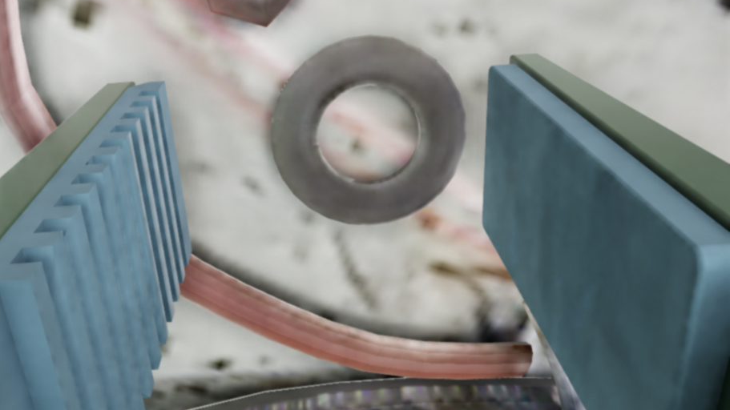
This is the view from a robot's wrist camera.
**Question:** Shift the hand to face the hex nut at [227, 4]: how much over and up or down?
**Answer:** 13mm to the left, 19mm up

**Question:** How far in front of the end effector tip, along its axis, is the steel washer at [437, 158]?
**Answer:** 13mm

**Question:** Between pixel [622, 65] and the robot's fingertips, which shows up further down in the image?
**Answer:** the robot's fingertips

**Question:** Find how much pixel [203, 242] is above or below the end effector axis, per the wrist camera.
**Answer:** 21mm down

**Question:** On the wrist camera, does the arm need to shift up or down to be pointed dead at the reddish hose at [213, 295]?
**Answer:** down

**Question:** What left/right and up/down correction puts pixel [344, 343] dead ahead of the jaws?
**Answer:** 3mm to the right, 36mm down

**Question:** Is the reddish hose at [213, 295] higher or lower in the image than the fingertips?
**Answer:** lower

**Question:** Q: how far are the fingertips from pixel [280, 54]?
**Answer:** 20mm

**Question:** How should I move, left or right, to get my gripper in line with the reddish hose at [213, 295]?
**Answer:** left

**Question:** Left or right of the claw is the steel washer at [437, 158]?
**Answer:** right

